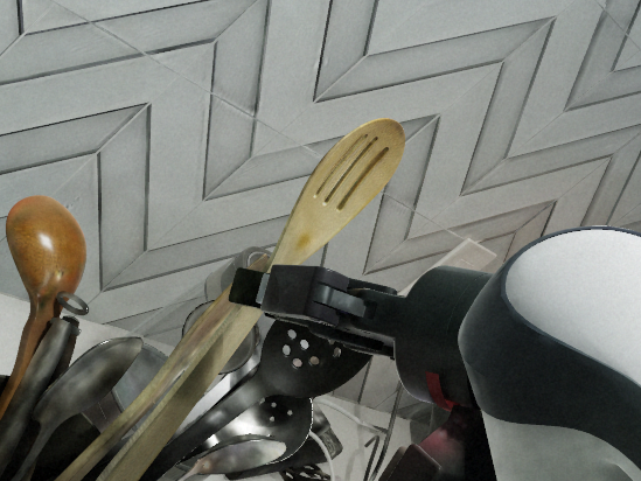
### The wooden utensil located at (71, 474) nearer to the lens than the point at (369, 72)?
Yep

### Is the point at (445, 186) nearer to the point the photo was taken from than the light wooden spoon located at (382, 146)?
Nope

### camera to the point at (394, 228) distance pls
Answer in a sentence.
From the look of it, the point at (394, 228) is 1401 mm from the camera.

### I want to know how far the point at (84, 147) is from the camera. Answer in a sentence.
From the viewpoint of this photo, the point at (84, 147) is 1085 mm away.

